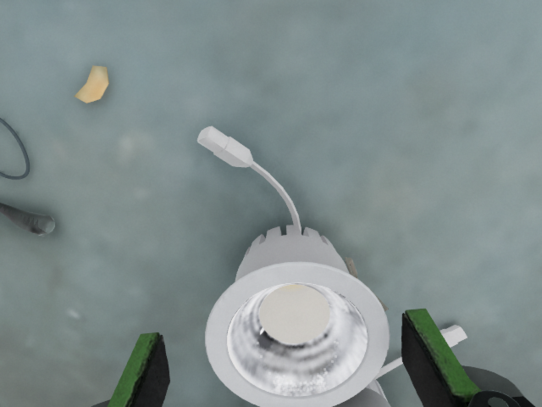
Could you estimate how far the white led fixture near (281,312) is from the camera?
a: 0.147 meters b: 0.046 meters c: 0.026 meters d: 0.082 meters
a

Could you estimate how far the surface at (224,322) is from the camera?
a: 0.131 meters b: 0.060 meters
a

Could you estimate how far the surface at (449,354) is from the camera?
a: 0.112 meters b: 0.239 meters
a

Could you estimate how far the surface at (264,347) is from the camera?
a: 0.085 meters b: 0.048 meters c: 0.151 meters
c

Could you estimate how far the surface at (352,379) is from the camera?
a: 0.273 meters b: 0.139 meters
b

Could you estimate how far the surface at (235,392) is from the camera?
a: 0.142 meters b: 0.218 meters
a

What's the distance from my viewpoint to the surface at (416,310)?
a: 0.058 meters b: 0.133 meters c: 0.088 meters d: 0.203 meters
b

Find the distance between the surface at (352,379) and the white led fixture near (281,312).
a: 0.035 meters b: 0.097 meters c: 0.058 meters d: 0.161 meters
a

